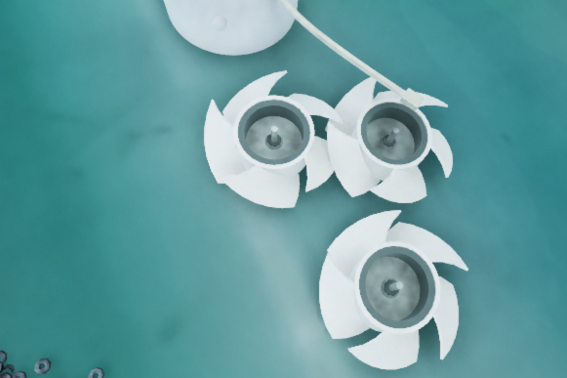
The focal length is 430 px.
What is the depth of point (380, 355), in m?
0.118
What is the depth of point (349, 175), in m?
0.141
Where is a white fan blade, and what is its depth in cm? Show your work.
Position in the image: (353, 281)
Opposite edges: (328, 248), (454, 338)
Size in the image = √((454 − 328)² + (338 − 248)²) = 155 px
Real size ≈ 4.5 cm
Depth = focal length × real size ÷ size in the image = 430 × 4.5 ÷ 155 = 12.5 cm
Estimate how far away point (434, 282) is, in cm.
12.5
